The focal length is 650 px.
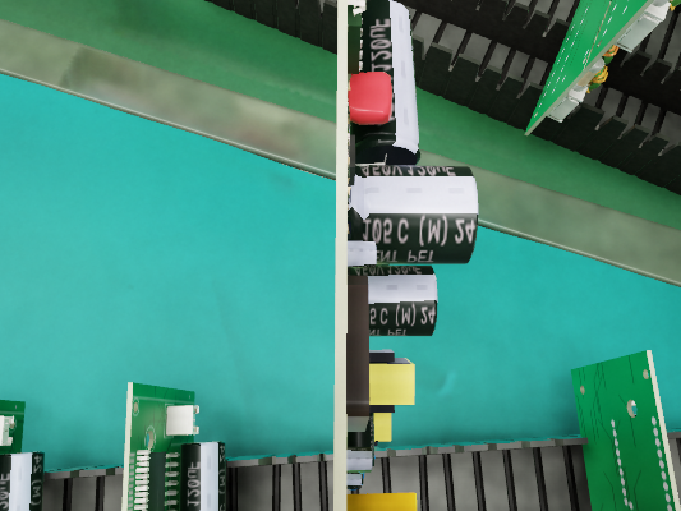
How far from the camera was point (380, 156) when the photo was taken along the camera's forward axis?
145 mm

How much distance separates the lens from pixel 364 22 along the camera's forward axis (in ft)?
0.500

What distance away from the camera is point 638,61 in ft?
1.016

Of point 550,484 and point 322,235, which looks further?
point 322,235

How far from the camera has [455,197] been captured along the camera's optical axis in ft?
0.427

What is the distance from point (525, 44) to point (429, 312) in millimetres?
204

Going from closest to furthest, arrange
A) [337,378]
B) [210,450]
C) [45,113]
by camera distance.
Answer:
[337,378] < [210,450] < [45,113]

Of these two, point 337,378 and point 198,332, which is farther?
point 198,332

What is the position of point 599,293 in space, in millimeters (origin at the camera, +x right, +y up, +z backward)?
(121, -18, -301)

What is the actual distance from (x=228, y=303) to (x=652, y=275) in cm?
19.8

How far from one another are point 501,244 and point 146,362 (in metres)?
0.170

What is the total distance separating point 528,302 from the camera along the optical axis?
0.299m

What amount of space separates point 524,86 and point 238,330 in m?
0.189

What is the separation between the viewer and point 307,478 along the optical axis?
0.267m

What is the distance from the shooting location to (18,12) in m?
0.347

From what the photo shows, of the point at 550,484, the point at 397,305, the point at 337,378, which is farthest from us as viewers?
the point at 550,484

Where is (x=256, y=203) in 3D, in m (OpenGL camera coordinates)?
(-0.040, 0.024, -0.309)

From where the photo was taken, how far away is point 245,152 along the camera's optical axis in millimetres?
316

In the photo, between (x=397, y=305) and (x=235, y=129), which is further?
(x=235, y=129)

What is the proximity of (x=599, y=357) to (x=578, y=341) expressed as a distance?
0.038 feet

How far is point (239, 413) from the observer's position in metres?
0.282

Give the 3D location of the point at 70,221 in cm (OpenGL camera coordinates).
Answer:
(-12.5, 1.6, -30.5)

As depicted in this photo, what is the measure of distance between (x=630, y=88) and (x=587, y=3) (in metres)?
0.053
